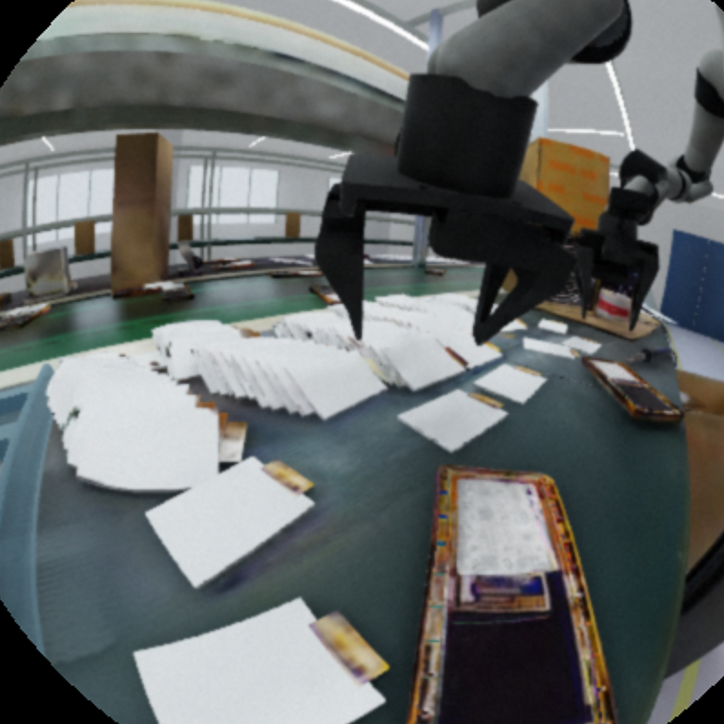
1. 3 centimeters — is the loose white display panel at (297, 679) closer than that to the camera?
No.
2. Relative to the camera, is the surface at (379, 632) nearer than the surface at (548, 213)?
Yes.
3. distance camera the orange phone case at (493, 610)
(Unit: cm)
6.9
